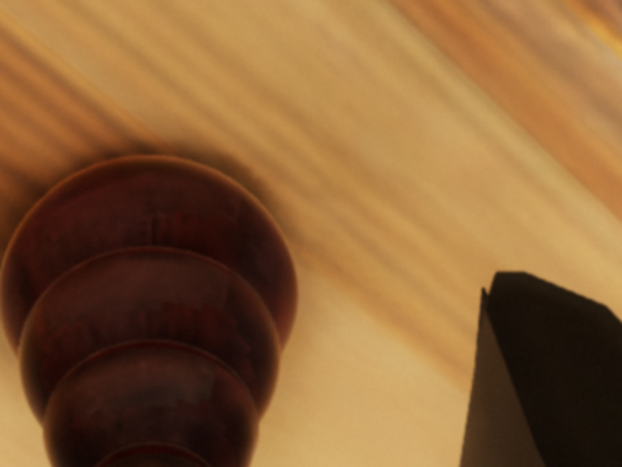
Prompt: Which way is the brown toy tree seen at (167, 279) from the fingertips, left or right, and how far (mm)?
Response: 3 to the left

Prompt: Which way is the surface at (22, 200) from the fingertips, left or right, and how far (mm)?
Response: 20 to the left

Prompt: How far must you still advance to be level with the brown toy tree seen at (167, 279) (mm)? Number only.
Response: 7

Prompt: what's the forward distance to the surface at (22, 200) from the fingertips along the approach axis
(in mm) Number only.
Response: 30

